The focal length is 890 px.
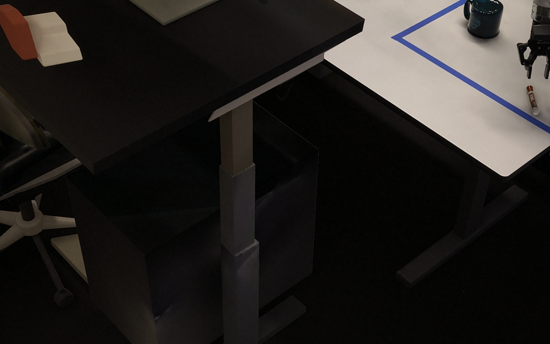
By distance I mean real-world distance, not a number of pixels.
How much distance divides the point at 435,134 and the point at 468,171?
539 mm

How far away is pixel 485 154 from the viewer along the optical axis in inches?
95.06

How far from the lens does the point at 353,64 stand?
2.696 meters

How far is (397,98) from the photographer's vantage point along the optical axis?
8.474 ft

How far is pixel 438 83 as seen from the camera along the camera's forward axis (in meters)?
2.635

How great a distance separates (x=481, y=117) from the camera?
2525mm

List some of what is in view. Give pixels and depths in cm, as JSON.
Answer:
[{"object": "dark blue mug", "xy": [484, 22], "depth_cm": 276.2}]

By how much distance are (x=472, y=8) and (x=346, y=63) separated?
441 millimetres

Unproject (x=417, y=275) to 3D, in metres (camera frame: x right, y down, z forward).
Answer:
(0.487, 0.353, 3.043)

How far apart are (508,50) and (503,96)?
238mm

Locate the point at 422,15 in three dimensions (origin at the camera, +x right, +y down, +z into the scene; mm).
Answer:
(477, -508, 2893)

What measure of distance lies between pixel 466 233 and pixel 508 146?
30.05 inches

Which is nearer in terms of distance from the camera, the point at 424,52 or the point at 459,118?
the point at 459,118

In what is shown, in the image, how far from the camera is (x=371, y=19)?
287.1cm

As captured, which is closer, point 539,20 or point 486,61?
point 539,20

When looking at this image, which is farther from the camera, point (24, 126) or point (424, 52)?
point (424, 52)

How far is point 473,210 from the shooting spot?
307.3 cm

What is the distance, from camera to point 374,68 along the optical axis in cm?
268.4
